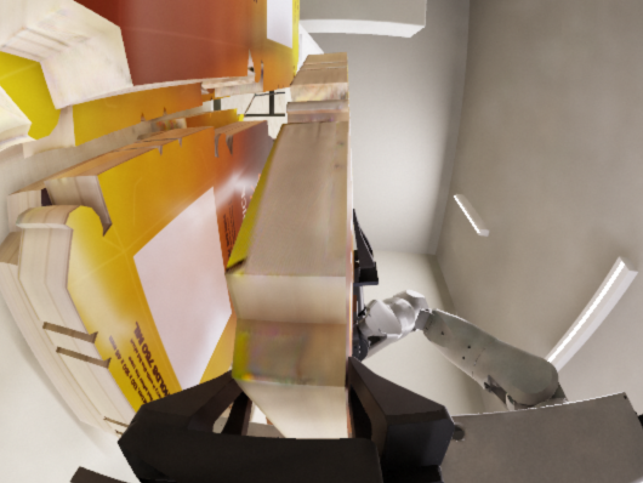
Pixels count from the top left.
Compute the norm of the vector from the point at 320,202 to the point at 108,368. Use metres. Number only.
0.134
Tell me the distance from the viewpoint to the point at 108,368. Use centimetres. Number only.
12.7
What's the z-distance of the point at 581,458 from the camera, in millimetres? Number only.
273
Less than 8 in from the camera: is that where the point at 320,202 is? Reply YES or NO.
YES
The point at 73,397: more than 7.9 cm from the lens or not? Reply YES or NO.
YES
